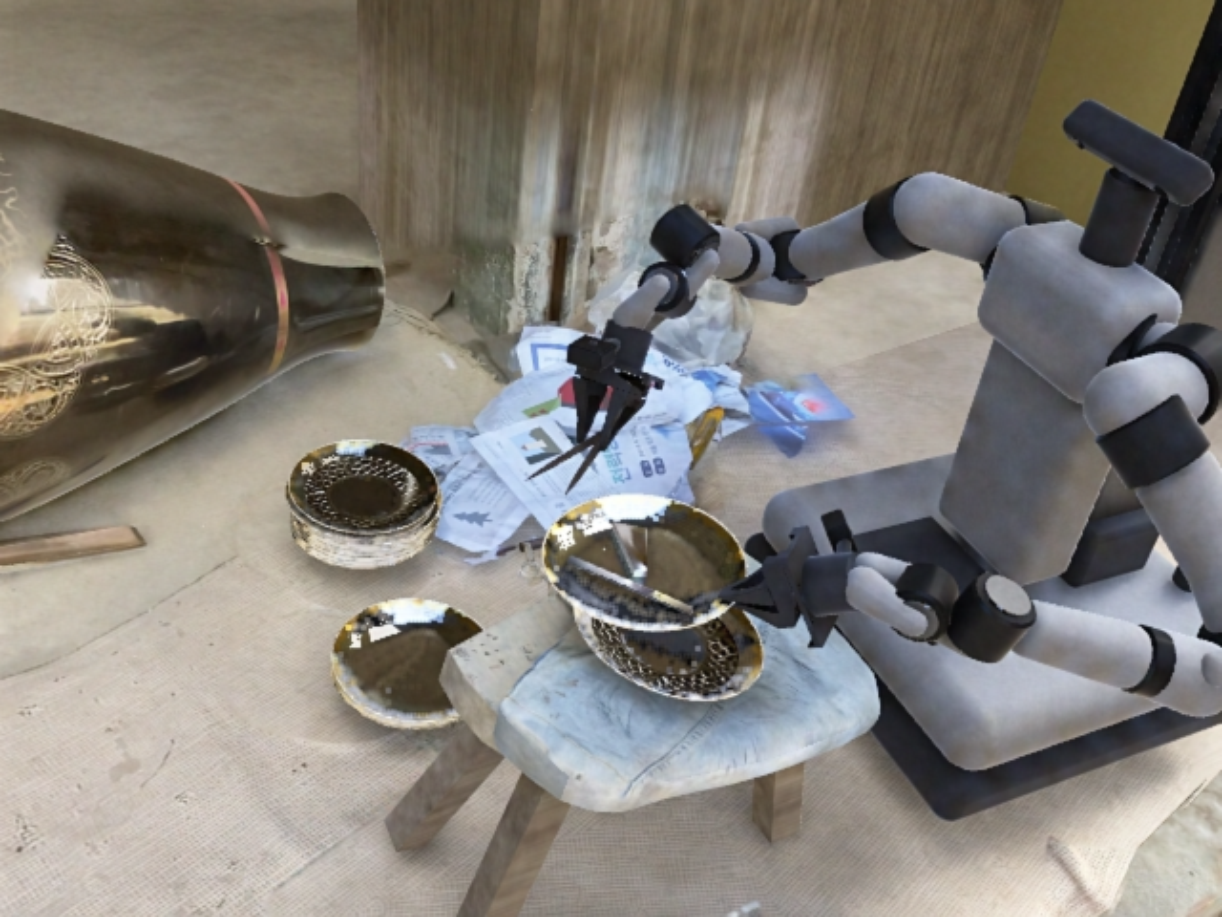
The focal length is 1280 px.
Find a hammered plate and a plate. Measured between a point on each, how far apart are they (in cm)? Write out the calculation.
Hammered plate: at (386, 482), depth: about 184.9 cm
Plate: at (692, 549), depth: about 133.6 cm
Difference across the image: about 41.2 cm
Depth difference = 184.9 - 133.6 = 51.3 cm
Total distance = sqrt(difference across the image^2 + depth difference^2) = sqrt(41.2^2 + 51.3^2) = 65.8 cm
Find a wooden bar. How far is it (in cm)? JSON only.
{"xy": [119, 535], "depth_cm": 178.1}
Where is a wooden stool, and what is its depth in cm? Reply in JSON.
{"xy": [409, 826], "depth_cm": 141.1}
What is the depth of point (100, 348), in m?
1.65
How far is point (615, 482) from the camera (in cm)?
194.2
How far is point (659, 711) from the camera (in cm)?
125.6
